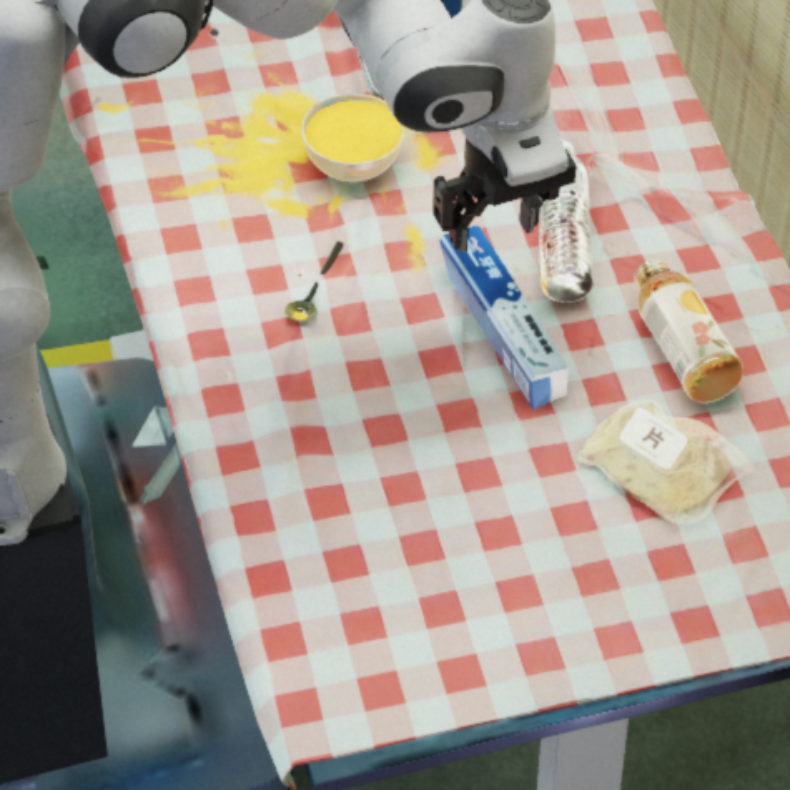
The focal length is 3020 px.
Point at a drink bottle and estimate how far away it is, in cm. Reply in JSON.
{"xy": [677, 335], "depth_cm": 316.9}
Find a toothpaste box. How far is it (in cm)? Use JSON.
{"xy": [546, 371], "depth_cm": 314.2}
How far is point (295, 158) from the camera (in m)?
3.40
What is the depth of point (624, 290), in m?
3.28
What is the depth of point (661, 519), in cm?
307.8
